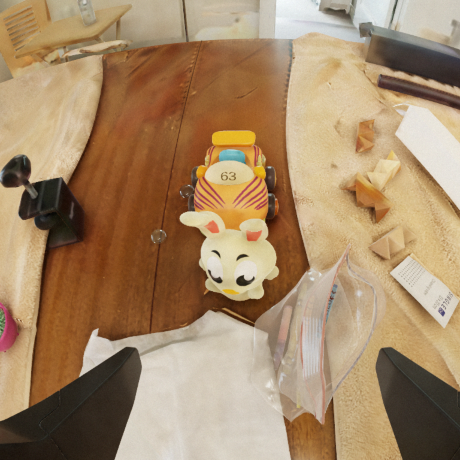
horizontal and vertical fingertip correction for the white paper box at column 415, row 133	Right: 7.9 inches, then up: 3.5 inches
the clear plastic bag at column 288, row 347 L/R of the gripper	Right
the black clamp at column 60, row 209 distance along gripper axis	7.6 inches
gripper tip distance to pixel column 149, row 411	8.1 inches
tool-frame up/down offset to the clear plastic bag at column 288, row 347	Down: 4.0 inches
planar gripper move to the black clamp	Left: 8.3 inches, then up: 0.5 inches
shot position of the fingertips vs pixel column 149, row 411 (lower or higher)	Higher
